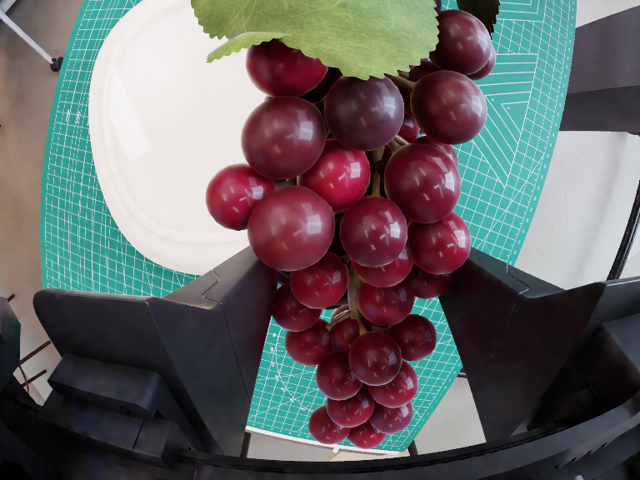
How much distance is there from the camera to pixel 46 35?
758 mm

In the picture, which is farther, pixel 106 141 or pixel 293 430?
pixel 293 430

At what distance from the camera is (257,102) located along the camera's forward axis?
0.501 feet

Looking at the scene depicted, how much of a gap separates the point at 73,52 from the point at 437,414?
1604mm

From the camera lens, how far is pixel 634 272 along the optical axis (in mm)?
1036

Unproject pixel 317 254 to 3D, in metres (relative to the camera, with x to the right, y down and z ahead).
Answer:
(-0.001, 0.003, 0.067)

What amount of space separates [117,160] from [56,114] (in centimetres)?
14.6

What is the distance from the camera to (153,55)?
0.470ft

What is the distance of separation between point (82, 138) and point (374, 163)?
26.9 cm

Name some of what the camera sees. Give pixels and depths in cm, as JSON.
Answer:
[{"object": "red grapes", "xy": [361, 191], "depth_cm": 7.0}]

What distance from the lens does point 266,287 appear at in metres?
0.09

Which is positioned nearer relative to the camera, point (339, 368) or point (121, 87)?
point (339, 368)

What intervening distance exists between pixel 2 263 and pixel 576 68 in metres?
2.21

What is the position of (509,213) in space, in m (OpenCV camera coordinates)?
(0.157, -0.022, 0.229)

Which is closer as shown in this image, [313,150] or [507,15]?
[313,150]

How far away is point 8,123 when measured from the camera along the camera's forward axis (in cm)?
85.3

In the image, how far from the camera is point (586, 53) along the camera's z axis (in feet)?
1.01

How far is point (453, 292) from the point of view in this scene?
0.295ft
